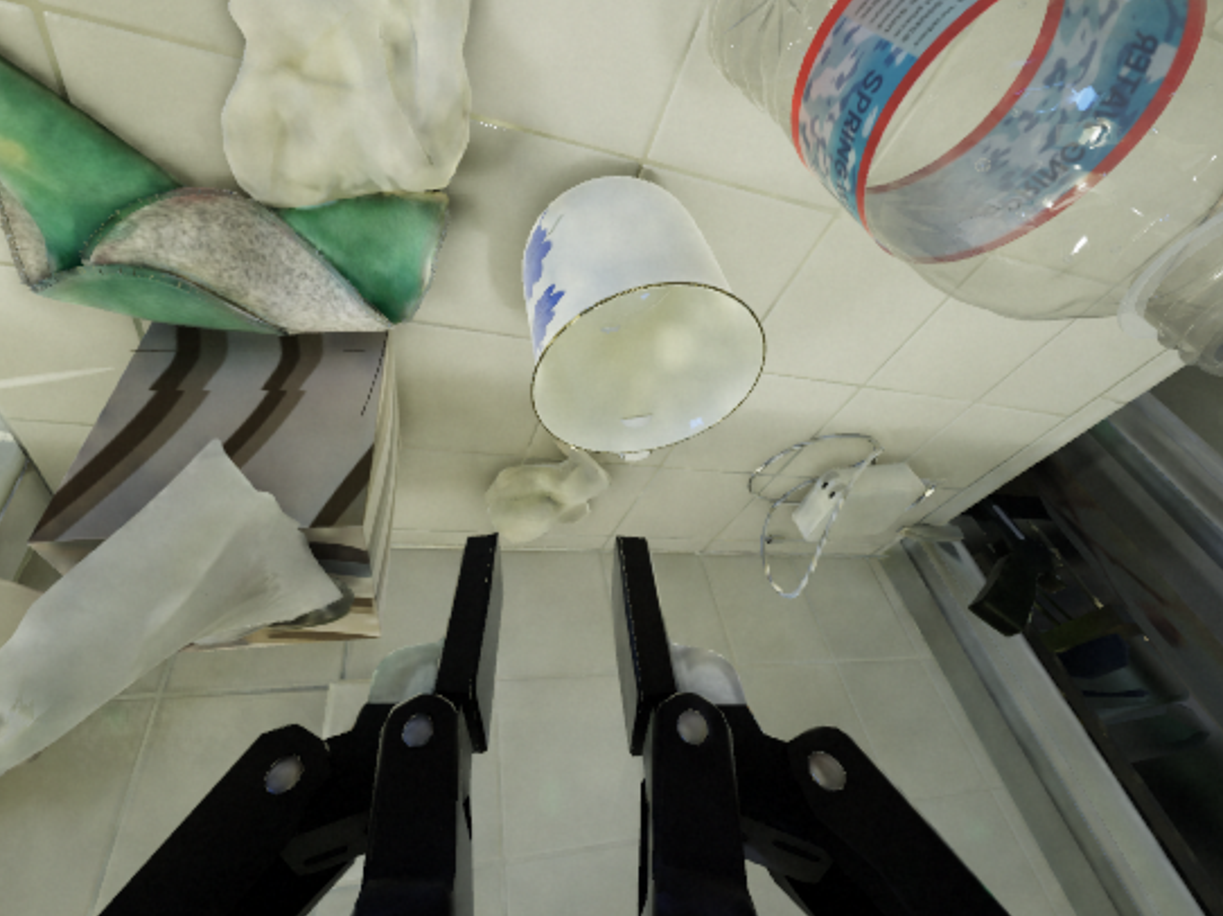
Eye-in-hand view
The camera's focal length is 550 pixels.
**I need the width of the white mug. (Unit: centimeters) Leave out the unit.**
8.1

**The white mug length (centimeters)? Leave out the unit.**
11.6

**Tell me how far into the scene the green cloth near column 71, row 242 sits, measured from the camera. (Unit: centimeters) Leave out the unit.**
22.6

